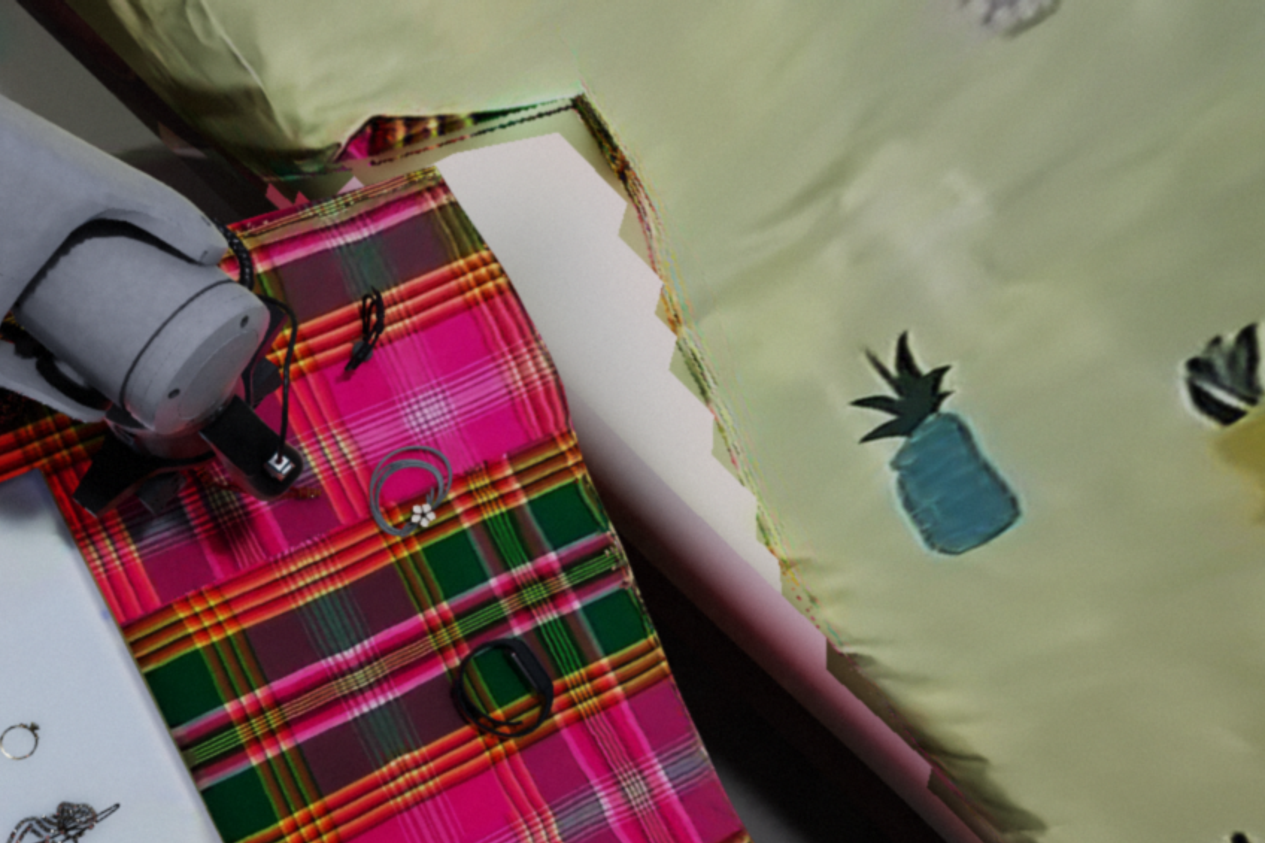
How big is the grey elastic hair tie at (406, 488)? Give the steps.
Actual span ~ 6.2 cm
Edge pixels: (385, 532), (428, 446)
Span in pixels = sqrt((428 - 385)**2 + (532 - 446)**2) = 96 px
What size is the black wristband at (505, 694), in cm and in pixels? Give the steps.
Actual span ~ 6.6 cm
Edge pixels: (473, 649), (532, 732)
Span in pixels = sqrt((532 - 473)**2 + (732 - 649)**2) = 102 px
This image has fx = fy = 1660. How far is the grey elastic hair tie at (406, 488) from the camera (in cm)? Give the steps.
Depth = focal length * actual span / span in pixels = 1660 * 6.2 / 96 = 107.2 cm
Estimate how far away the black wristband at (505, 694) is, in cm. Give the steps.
Depth = focal length * actual span / span in pixels = 1660 * 6.6 / 102 = 107.4 cm
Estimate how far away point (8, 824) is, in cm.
94.7
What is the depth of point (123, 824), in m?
0.969
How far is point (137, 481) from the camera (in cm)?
89.1
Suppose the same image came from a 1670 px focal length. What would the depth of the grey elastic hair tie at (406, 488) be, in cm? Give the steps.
Depth = focal length * actual span / span in pixels = 1670 * 6.2 / 96 = 107.9 cm
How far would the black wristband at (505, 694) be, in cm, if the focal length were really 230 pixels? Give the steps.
Depth = focal length * actual span / span in pixels = 230 * 6.6 / 102 = 14.9 cm
